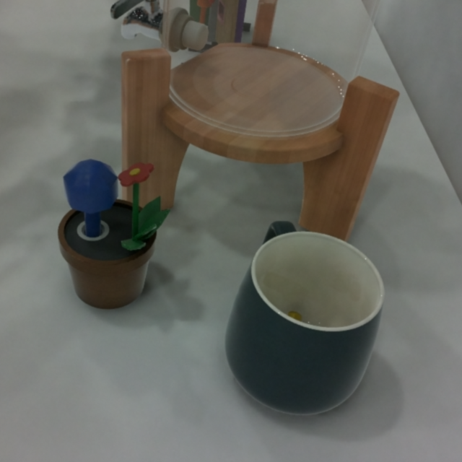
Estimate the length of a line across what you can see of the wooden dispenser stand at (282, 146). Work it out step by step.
Physical span ≈ 18.8 cm
Edge pixels: (121, 119), (375, 162)
Span in the image = √((375 - 121)² + (162 - 119)²) = 258 px
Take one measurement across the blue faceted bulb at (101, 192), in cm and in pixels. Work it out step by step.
Physical span ≈ 3.4 cm
Edge pixels: (71, 208), (118, 183)
Span in the image = √((118 - 71)² + (208 - 183)²) = 53 px
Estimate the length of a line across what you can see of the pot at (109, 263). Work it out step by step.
Physical span ≈ 6.9 cm
Edge pixels: (64, 259), (162, 222)
Span in the image = √((162 - 64)² + (259 - 222)²) = 105 px
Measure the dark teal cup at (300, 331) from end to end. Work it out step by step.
Physical span ≈ 11.1 cm
Edge pixels: (273, 409), (334, 237)
Span in the image = √((334 - 273)² + (409 - 237)²) = 182 px
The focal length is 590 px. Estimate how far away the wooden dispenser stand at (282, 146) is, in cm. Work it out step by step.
Depth = focal length × physical span / span in the image = 590 × 18.8 / 258 = 43.0 cm
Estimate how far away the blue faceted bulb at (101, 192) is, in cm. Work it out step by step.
Depth = focal length × physical span / span in the image = 590 × 3.4 / 53 = 37.8 cm
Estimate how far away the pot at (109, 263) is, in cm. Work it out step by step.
Depth = focal length × physical span / span in the image = 590 × 6.9 / 105 = 38.8 cm
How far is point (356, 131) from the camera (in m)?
0.419
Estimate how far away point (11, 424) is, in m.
0.351
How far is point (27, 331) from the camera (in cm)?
40.0
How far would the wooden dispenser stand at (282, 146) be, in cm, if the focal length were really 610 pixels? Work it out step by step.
Depth = focal length × physical span / span in the image = 610 × 18.8 / 258 = 44.4 cm
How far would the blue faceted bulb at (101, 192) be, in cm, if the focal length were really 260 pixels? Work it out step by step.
Depth = focal length × physical span / span in the image = 260 × 3.4 / 53 = 16.7 cm
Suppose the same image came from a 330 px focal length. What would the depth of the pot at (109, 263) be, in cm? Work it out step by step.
Depth = focal length × physical span / span in the image = 330 × 6.9 / 105 = 21.7 cm
